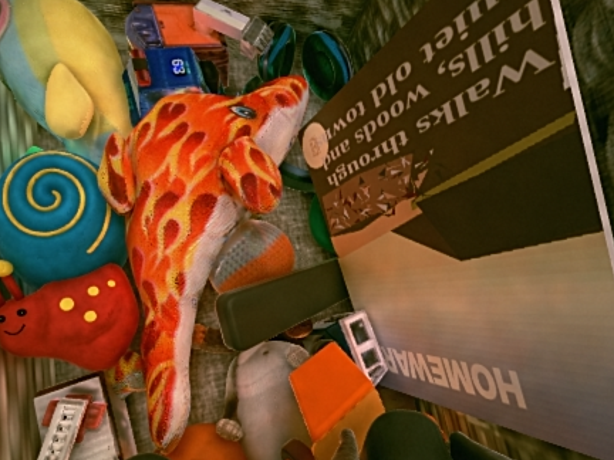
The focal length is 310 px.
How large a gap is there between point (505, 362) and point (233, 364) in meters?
0.214

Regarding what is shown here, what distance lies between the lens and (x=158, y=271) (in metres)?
0.227

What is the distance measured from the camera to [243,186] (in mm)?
210

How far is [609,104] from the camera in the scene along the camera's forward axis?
15.1 cm

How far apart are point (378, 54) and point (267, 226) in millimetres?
150

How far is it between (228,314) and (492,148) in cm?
18.7

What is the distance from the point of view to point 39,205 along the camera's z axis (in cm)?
20.9

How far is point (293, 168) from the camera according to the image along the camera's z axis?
33.0 centimetres

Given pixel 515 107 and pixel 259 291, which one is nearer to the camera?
pixel 515 107

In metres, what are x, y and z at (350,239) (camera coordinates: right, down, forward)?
(0.041, 0.012, 0.276)

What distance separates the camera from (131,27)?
0.984 ft

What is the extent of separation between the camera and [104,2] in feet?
1.033

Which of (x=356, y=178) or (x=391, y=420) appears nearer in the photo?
(x=391, y=420)

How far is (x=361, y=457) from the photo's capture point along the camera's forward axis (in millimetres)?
119

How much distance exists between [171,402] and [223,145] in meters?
0.181

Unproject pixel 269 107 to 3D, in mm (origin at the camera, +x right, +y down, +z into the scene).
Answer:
(-28, -93, 262)
